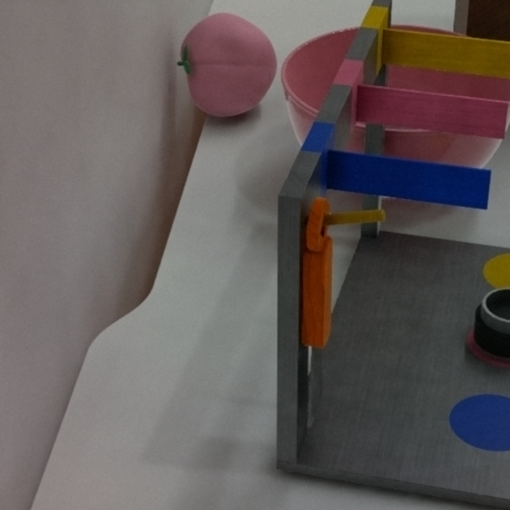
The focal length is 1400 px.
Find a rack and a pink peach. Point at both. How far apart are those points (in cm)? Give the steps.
Rack: at (433, 419), depth: about 69.9 cm
Pink peach: at (234, 55), depth: about 94.2 cm
Difference across the image: about 25.0 cm
Depth difference = 94.2 - 69.9 = 24.3 cm
Distance = sqrt(difference across the image^2 + depth difference^2) = sqrt(25.0^2 + 24.3^2) = 34.9 cm
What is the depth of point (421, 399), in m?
0.712
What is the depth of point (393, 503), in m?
0.661
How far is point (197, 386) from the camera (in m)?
0.732
